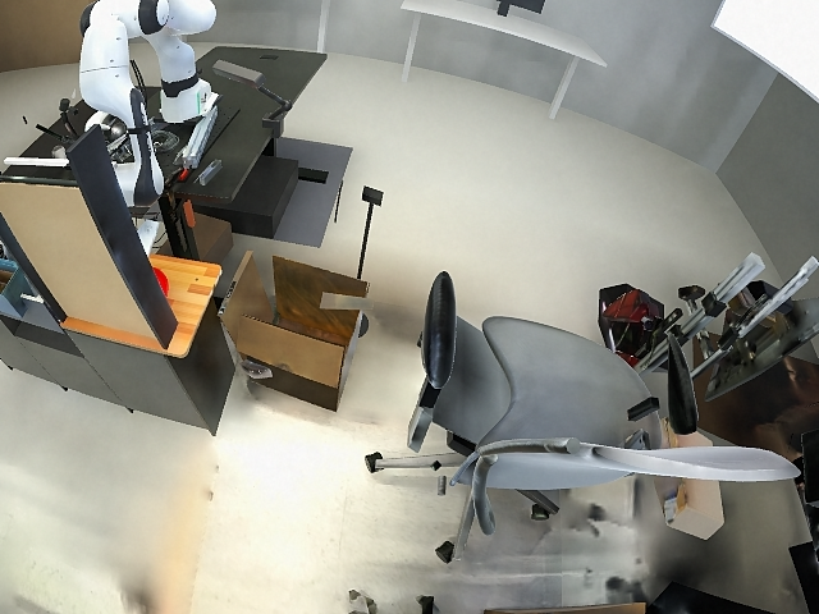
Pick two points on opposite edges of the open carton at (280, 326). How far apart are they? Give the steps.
Real span ≈ 44.1 cm
Edge pixels: (220, 308), (355, 348)
Span in pixels = √((355 - 220)² + (348 - 308)²) = 141 px
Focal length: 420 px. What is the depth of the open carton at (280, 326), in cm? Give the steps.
Distance = focal length · real span / span in pixels = 420 · 44.1 / 141 = 131.4 cm
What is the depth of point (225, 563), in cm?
106.0
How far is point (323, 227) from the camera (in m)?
1.99
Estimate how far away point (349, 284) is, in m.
1.40
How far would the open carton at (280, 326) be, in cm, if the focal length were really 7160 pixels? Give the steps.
Distance = focal length · real span / span in pixels = 7160 · 44.1 / 141 = 2239.4 cm
